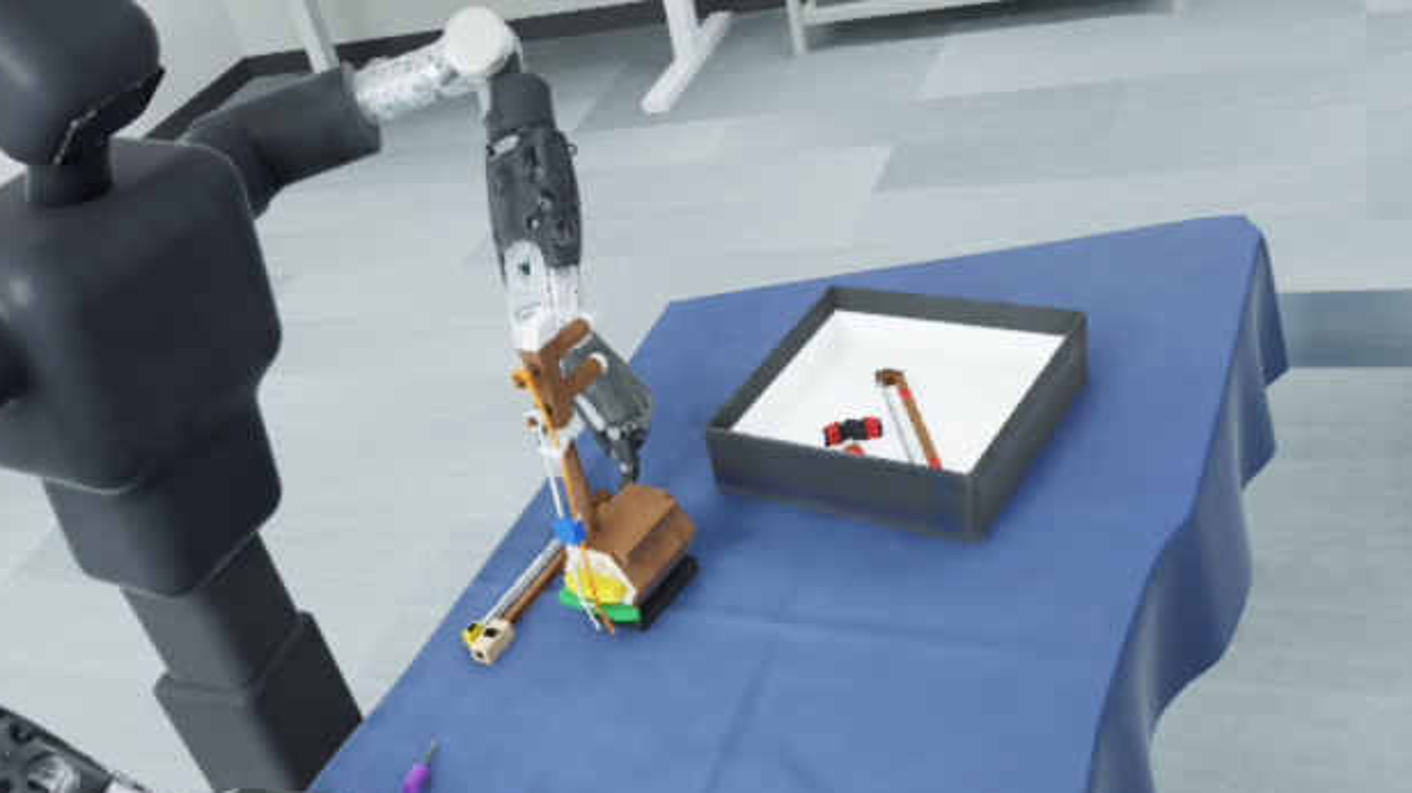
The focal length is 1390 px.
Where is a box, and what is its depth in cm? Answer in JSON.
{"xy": [1009, 399], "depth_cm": 129.3}
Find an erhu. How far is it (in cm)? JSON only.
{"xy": [645, 544], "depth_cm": 115.5}
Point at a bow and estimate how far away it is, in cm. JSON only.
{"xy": [500, 633], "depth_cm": 120.9}
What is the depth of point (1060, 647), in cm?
104.5
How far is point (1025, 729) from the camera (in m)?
0.993
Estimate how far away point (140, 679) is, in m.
2.549
